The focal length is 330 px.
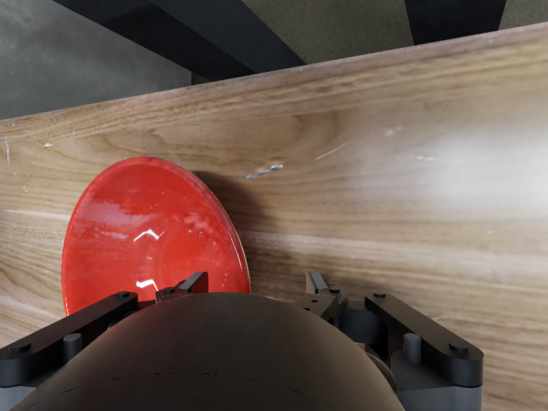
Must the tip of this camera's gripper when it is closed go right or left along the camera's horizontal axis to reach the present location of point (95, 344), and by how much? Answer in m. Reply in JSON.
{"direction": "left", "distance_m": 0.018}

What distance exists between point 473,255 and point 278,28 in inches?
49.64

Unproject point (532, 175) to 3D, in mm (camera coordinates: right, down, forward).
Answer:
(121, -14, 153)

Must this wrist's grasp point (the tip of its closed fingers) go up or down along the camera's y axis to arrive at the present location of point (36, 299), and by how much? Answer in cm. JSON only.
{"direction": "down", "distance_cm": 5.5}

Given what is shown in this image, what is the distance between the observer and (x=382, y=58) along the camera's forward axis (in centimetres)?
18.4

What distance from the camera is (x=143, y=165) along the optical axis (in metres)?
0.201

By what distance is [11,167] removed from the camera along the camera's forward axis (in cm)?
38.4

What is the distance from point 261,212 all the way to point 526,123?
0.497ft

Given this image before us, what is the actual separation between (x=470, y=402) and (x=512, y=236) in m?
0.101

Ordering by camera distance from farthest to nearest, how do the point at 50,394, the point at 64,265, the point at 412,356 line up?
the point at 64,265 → the point at 412,356 → the point at 50,394

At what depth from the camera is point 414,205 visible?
0.177m

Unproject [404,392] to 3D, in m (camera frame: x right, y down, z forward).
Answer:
(0.034, 0.049, 0.085)

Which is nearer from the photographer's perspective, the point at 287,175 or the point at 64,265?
the point at 287,175

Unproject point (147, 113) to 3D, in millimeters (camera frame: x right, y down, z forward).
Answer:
(-107, -77, 275)

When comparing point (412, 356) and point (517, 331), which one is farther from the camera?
point (517, 331)

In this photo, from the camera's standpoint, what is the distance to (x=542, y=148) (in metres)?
0.151

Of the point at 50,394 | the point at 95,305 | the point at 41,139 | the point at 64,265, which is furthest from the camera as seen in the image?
the point at 41,139

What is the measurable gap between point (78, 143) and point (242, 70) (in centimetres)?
55.6

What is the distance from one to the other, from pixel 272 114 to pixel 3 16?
985 mm

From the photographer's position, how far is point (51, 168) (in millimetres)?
344

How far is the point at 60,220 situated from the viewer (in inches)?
13.27

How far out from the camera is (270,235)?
8.65 inches

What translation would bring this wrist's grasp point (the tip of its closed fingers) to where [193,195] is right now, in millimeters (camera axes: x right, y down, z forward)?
(-44, -55, 32)

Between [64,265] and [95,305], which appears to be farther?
[64,265]

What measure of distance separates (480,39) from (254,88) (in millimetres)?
132

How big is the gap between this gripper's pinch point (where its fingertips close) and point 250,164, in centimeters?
8.7

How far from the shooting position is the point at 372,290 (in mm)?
188
